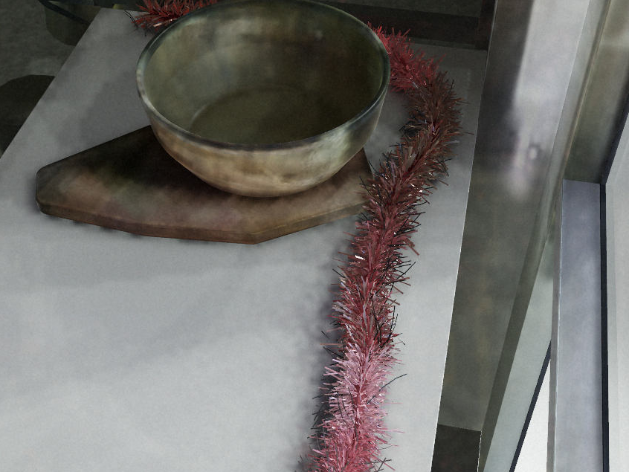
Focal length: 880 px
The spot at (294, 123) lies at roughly 1.25 m from the camera.
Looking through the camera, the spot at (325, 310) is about 1.06 m away.
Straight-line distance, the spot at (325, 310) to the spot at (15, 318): 0.37 m.
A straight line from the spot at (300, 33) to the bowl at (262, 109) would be 0.12 m long.
